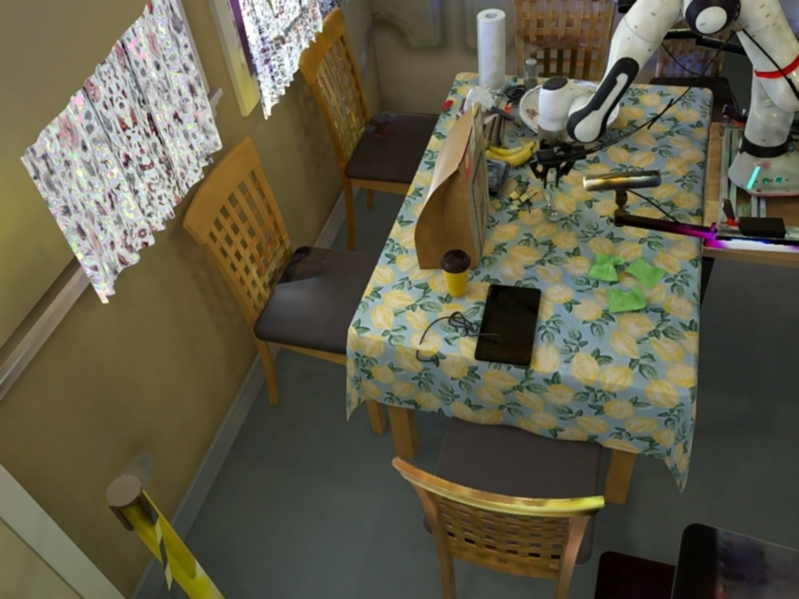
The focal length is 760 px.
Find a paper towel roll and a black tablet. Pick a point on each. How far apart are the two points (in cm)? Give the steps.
Paper towel roll: at (488, 54), depth ≈ 272.1 cm
Black tablet: at (518, 337), depth ≈ 200.9 cm
Offset across the image ≈ 97.5 cm
Depth offset = 272.1 - 200.9 = 71.2 cm
Total distance = √(offset across the image² + depth offset²) = √(97.5² + 71.2²) = 120.7 cm
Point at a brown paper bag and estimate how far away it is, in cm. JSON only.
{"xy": [455, 196], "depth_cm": 203.1}
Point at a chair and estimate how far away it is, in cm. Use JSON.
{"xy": [388, 162], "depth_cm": 305.0}
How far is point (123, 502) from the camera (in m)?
1.50
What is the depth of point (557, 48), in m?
3.16
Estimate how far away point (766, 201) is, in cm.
219.4
